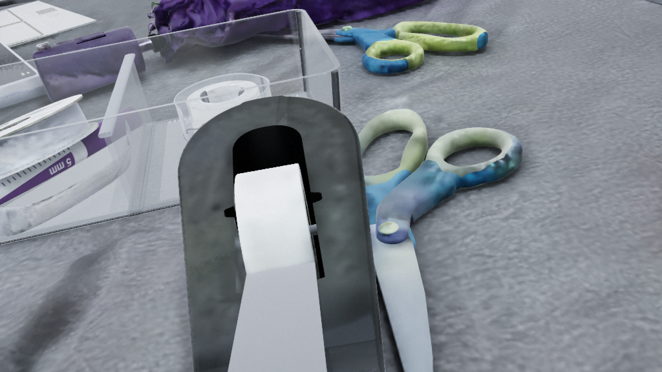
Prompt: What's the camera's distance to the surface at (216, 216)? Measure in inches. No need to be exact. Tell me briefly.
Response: Estimated at 8 inches.

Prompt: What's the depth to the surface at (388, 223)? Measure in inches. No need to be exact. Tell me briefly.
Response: 10 inches, roughly.

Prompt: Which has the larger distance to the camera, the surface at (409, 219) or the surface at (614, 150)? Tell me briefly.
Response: The surface at (614, 150), I'd say.

